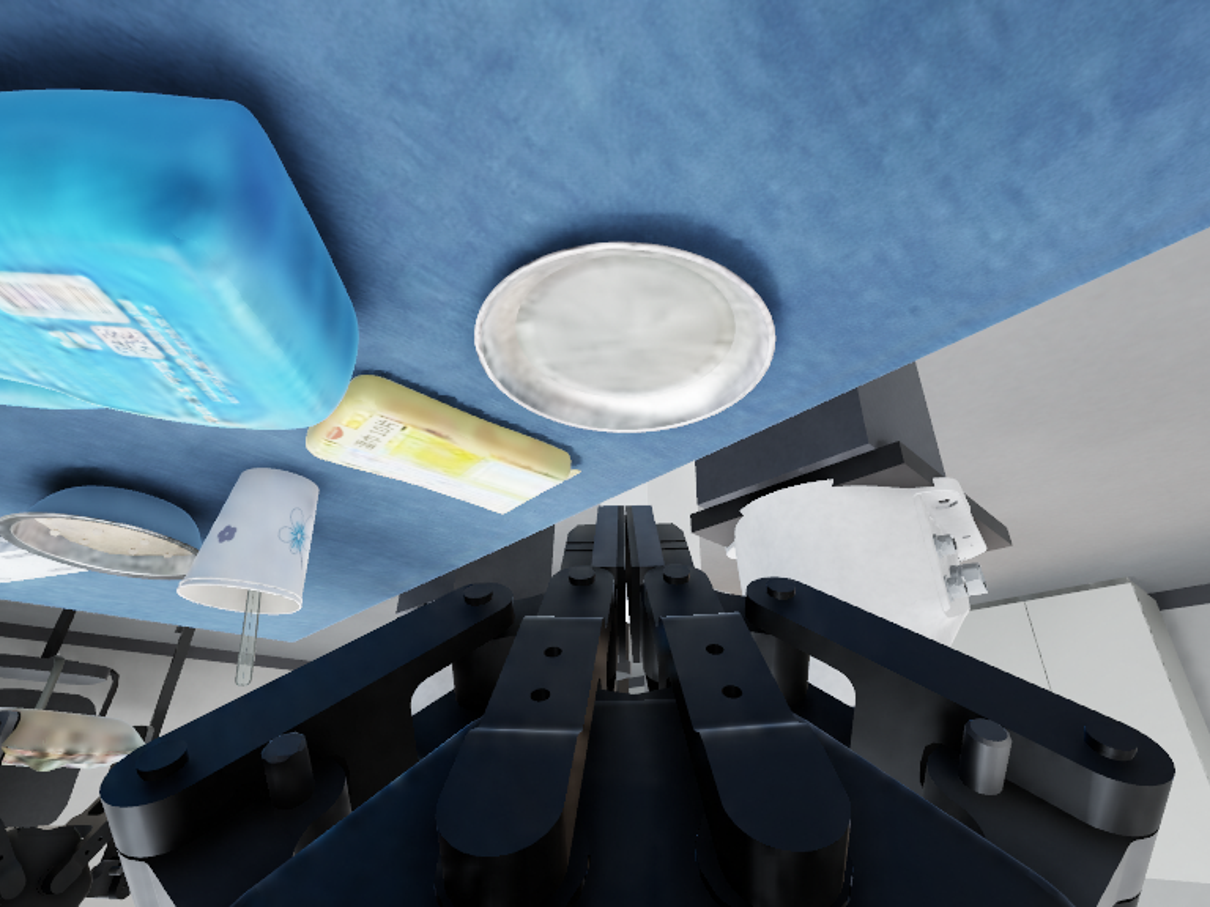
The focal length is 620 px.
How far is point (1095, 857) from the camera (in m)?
0.068
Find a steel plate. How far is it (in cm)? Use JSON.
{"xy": [542, 322], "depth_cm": 28.9}
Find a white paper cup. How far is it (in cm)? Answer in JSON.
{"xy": [246, 550], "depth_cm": 39.5}
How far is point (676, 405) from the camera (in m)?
0.341
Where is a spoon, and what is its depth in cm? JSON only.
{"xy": [252, 625], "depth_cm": 43.1}
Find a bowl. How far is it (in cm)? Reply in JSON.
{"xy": [76, 512], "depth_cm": 42.5}
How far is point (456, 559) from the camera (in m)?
0.598
